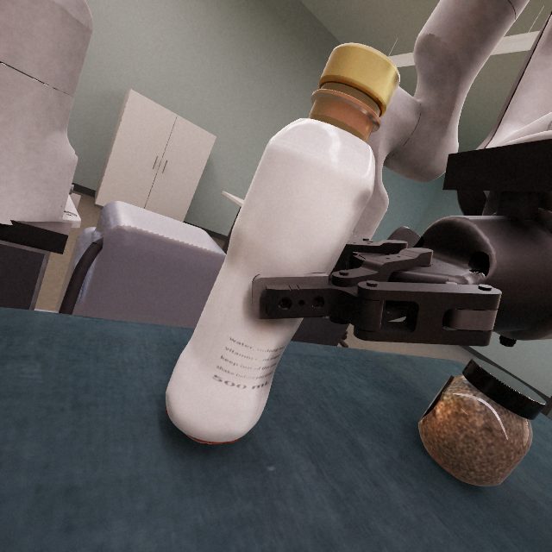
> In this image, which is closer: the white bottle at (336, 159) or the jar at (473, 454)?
the white bottle
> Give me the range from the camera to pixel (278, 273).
5.9 inches
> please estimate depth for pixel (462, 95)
18.6 inches
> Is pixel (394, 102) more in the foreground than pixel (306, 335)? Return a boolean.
true
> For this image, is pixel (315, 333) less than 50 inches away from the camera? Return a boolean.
true
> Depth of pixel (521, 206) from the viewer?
7.1 inches
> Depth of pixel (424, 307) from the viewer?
5.0 inches
